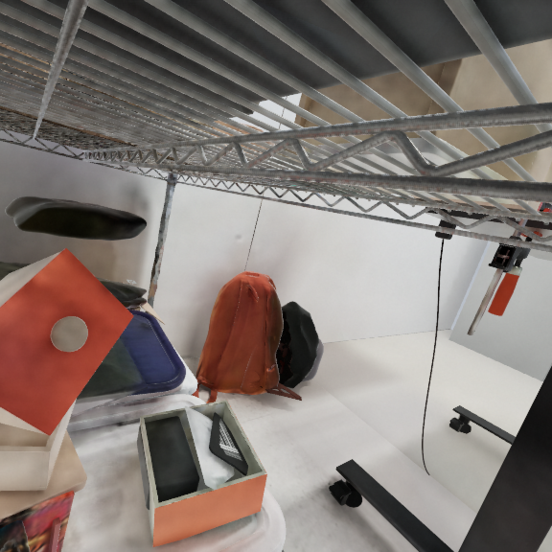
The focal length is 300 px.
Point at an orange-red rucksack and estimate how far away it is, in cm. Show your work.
Location: (240, 318)
Edge pixels: (243, 272), (247, 393)
Size in pixels = √((247 − 243)² + (393 − 272)²) = 121 px
Actual size ≈ 45.7 cm
Distance = focal length × actual size / size in pixels = 300 × 45.7 / 121 = 113.3 cm
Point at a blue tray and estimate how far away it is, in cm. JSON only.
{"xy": [149, 360], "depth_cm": 55.8}
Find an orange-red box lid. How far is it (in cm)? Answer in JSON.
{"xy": [12, 366], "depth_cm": 21.3}
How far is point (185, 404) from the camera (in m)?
0.55
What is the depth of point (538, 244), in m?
0.28
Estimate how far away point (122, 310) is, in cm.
29.2
